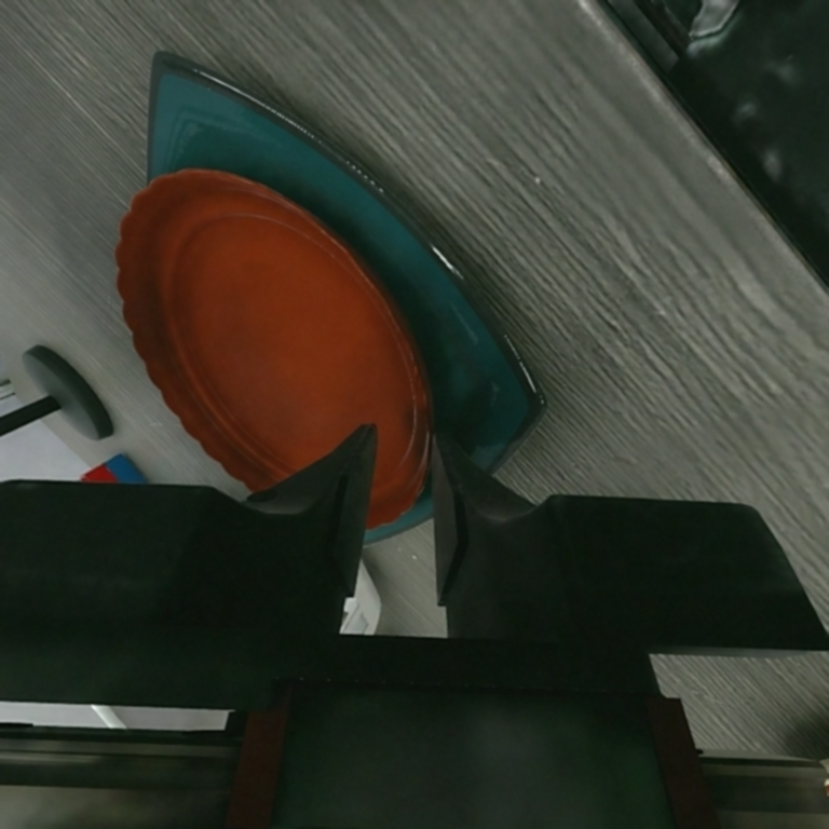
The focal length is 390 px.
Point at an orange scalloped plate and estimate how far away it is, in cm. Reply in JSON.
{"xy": [296, 375], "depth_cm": 19.2}
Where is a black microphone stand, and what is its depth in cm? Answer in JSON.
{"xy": [70, 398], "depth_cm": 37.9}
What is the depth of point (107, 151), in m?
0.191
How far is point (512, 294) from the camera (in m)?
0.132
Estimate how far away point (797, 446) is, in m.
0.115
